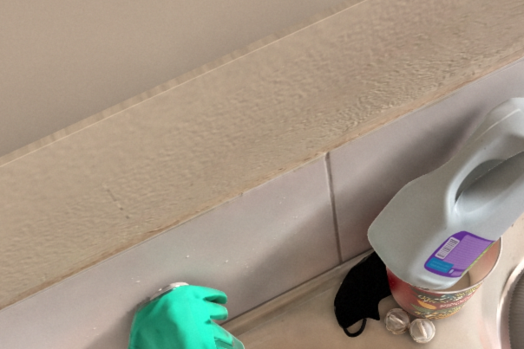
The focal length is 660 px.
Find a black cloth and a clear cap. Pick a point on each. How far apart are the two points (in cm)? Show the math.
Black cloth: at (352, 303), depth ≈ 102.3 cm
Clear cap: at (423, 329), depth ≈ 97.5 cm
Gap across the image ≈ 10.4 cm
Depth gap = 102.3 - 97.5 = 4.8 cm
Straight-line distance = √(gap across the image² + depth gap²) = √(10.4² + 4.8²) = 11.5 cm
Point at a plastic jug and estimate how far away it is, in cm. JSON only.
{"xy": [434, 234], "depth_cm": 79.3}
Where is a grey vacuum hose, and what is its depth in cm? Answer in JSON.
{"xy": [517, 344], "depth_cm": 109.3}
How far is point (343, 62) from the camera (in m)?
0.65
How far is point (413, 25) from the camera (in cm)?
65.4
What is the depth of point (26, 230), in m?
0.64
